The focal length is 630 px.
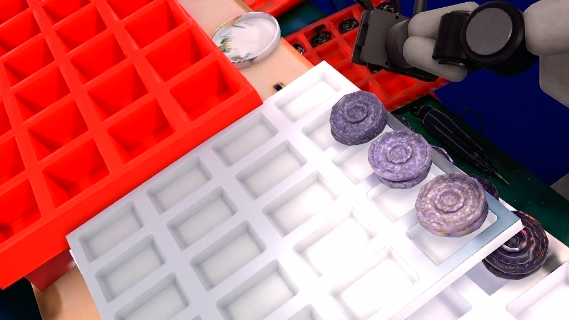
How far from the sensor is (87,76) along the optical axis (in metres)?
0.76

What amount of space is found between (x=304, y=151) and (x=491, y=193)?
0.16 metres

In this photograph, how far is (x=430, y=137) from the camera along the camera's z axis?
4.026ft

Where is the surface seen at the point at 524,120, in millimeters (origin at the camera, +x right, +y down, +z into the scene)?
(802, -131, 2109)

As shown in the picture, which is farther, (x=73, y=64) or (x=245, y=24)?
(x=245, y=24)

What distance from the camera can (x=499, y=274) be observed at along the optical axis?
0.46 m

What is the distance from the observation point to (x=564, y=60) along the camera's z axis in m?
1.01

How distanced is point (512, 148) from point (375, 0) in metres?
0.83

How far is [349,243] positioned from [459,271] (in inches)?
3.49

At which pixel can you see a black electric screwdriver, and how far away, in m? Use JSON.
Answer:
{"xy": [465, 145], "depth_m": 1.147}

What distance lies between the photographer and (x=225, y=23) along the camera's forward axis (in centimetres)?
83.6

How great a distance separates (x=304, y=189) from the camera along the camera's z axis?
0.55 m

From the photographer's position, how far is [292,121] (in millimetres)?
596

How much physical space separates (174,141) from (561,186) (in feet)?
4.58

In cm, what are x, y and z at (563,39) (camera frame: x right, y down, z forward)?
(25.2, -10.9, 57.1)

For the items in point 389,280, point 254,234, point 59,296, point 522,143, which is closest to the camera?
point 389,280

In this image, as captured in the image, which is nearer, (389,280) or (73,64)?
(389,280)

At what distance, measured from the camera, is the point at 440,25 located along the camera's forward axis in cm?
68.0
